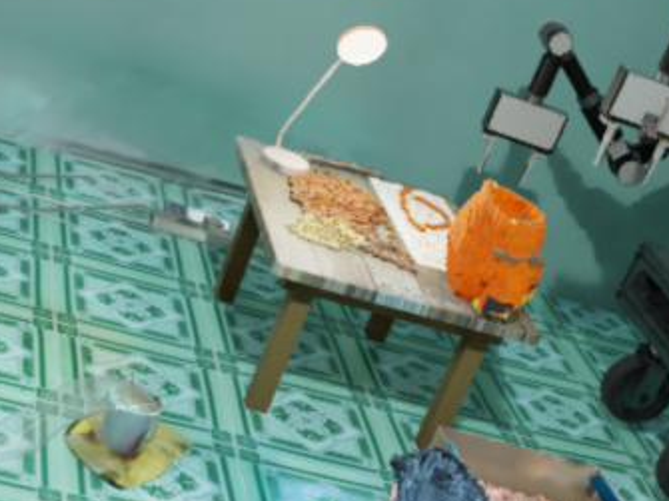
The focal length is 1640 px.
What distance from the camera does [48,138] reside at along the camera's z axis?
3.76 metres

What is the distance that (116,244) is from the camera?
3.41 metres

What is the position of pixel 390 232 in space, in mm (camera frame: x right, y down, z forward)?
(105, -33, 3109)

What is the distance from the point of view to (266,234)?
2875mm

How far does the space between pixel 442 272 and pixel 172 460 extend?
66.8 centimetres

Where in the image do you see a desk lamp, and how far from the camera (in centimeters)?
[350, 44], 306.9 centimeters

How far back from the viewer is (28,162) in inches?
144.04

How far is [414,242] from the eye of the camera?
3.10 meters

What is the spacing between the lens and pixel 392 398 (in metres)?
3.20

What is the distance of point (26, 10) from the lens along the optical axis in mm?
3629

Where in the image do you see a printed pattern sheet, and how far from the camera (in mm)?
(426, 242), 3127 mm

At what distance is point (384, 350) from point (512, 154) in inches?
30.88

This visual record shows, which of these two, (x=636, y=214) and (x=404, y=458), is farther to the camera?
(x=636, y=214)

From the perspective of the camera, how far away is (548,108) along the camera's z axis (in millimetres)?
3374

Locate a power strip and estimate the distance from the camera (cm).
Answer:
(214, 230), 360.7 cm

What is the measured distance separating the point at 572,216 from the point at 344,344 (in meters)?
0.95

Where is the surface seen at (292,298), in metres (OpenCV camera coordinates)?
(-0.073, 0.083, 2.839)

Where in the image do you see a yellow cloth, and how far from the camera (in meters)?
(158, 462), 2.606 meters

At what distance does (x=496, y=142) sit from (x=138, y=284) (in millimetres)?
1092
